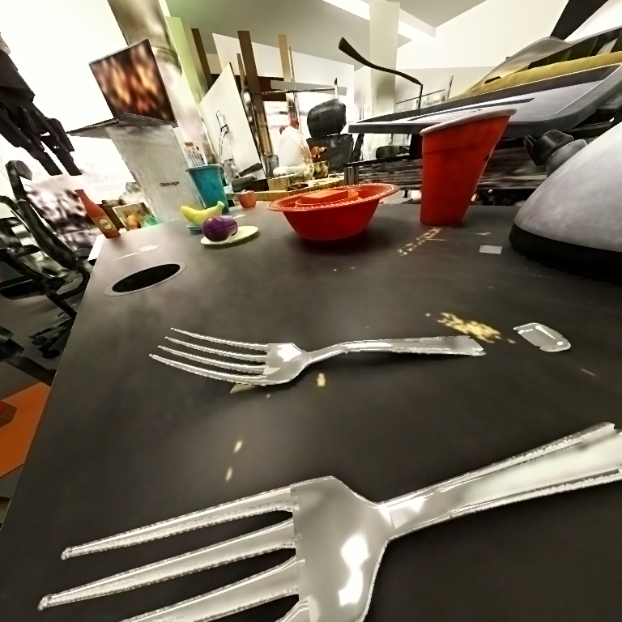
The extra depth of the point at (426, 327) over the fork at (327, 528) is 0.055 metres.
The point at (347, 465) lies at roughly 0.062 metres from the camera.
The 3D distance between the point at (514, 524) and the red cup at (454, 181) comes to 0.271 metres.
